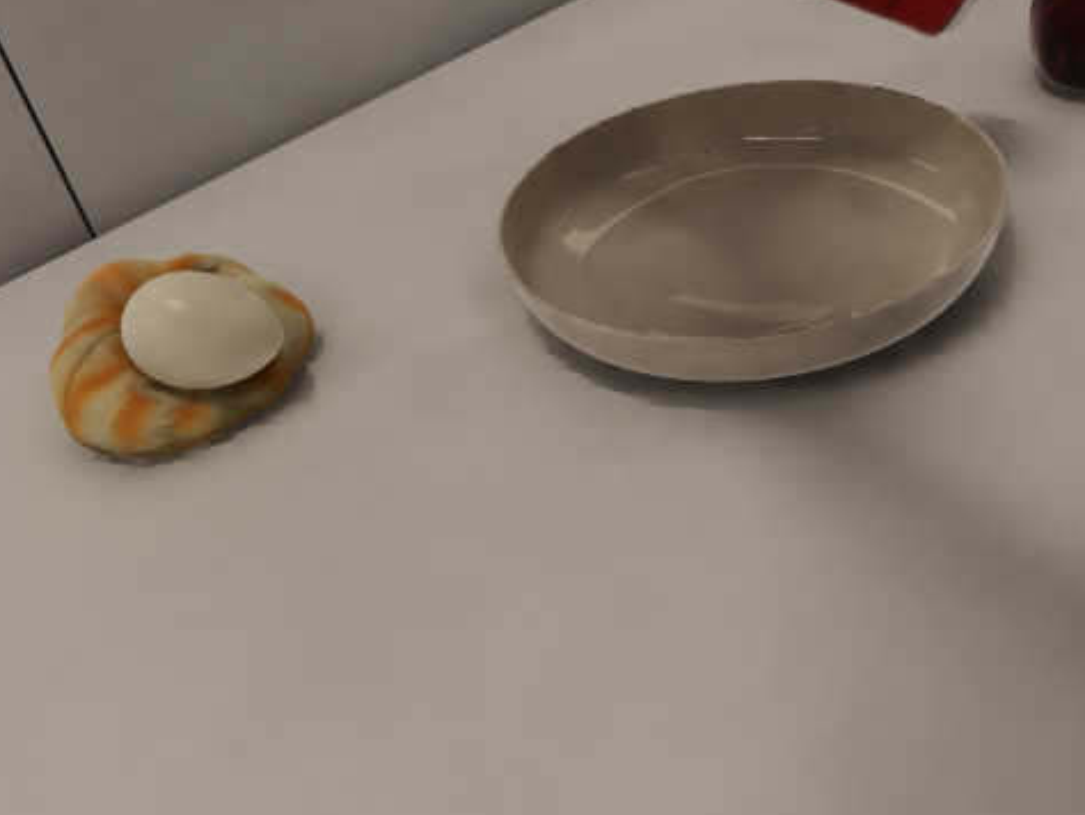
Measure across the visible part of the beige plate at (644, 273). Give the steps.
Physical span ≈ 21.0 cm
Edge pixels: (501, 262), (1009, 199)
Span in the image = √((1009 − 501)² + (262 − 199)²) = 512 px
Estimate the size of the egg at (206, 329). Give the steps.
Physical span ≈ 6.0 cm
Edge pixels: (121, 329), (281, 329)
Span in the image = 281 − 121 = 160 px
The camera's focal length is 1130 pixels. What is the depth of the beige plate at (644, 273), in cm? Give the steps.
Distance from the camera = focal length × physical span ÷ span in the image = 1130 × 21.0 ÷ 512 = 46.3 cm
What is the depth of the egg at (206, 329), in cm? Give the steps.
Distance from the camera = focal length × physical span ÷ span in the image = 1130 × 6.0 ÷ 160 = 42.4 cm
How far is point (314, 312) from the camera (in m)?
0.52
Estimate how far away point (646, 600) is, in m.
0.35
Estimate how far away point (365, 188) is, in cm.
60.8
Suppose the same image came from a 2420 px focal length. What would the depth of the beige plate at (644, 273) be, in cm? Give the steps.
Distance from the camera = focal length × physical span ÷ span in the image = 2420 × 21.0 ÷ 512 = 99.3 cm
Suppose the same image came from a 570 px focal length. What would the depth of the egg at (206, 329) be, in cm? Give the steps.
Distance from the camera = focal length × physical span ÷ span in the image = 570 × 6.0 ÷ 160 = 21.4 cm
